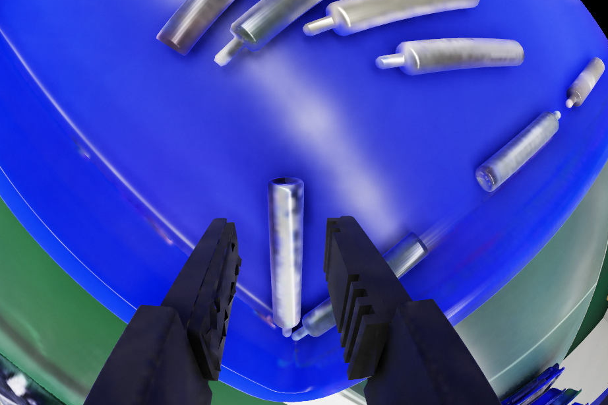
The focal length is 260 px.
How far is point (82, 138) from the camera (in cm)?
6.6
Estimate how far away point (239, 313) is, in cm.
9.4
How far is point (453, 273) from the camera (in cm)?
8.3
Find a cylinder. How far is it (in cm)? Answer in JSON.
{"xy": [285, 234], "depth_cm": 7.6}
